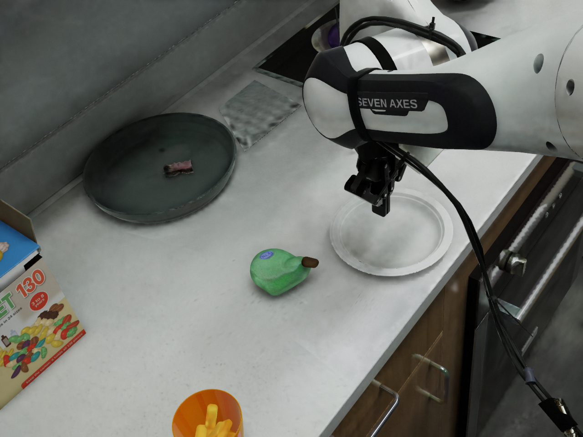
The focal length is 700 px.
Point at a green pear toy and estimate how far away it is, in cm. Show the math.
Pixel: (275, 278)
Opposite edges: (250, 265), (303, 279)
Span in pixels = √((303 - 250)² + (279 - 265)²) = 55 px
Physical span ≈ 7.5 cm
Depth = focal length × physical span / span in pixels = 700 × 7.5 / 55 = 95.5 cm
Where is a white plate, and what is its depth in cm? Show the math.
Pixel: (404, 249)
Opposite edges: (332, 246), (451, 220)
Span in pixels = √((451 - 332)² + (246 - 220)²) = 122 px
Physical span ≈ 17.5 cm
Depth = focal length × physical span / span in pixels = 700 × 17.5 / 122 = 100.4 cm
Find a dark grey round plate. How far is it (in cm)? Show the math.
Pixel: (141, 150)
Opposite edges: (86, 193), (235, 143)
Span in pixels = √((235 - 86)² + (193 - 143)²) = 157 px
Physical span ≈ 26.0 cm
Depth = focal length × physical span / span in pixels = 700 × 26.0 / 157 = 115.9 cm
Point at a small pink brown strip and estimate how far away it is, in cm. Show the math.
Pixel: (176, 170)
Opposite edges: (164, 171), (192, 165)
Span in pixels = √((192 - 164)² + (171 - 165)²) = 29 px
Physical span ≈ 4.9 cm
Depth = focal length × physical span / span in pixels = 700 × 4.9 / 29 = 118.3 cm
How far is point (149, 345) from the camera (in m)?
0.945
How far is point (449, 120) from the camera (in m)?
0.536
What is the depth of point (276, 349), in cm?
91.3
